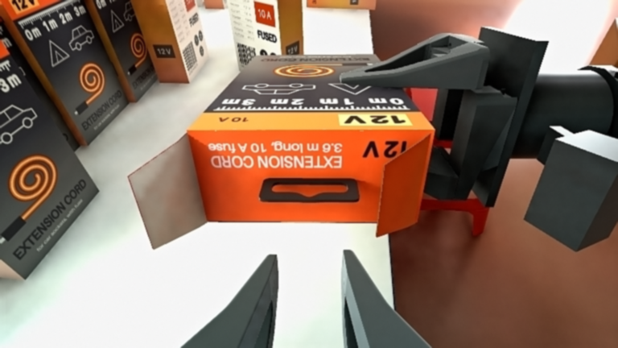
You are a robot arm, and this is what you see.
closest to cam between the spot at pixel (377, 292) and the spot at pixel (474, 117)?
spot at pixel (377, 292)

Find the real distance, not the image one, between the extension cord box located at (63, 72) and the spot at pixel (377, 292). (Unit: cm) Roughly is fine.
43

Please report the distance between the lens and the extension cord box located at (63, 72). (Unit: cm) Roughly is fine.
36

